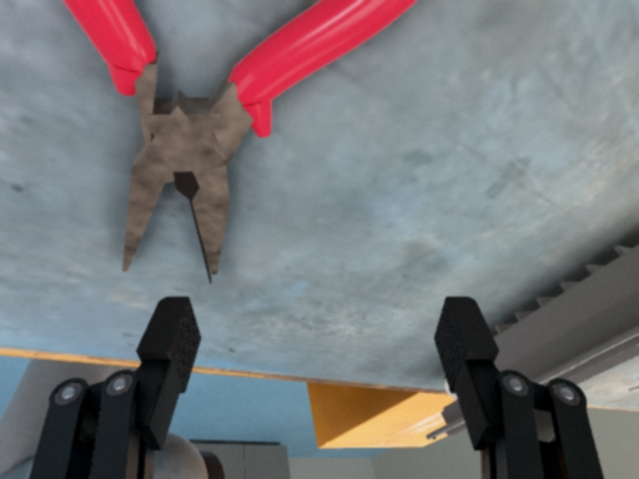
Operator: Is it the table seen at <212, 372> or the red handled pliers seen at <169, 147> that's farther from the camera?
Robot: table
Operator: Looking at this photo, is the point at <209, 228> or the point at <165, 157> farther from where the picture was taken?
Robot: point at <209, 228>
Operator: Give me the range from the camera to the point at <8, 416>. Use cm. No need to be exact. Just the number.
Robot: 55
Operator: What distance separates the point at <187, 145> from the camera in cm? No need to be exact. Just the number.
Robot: 10
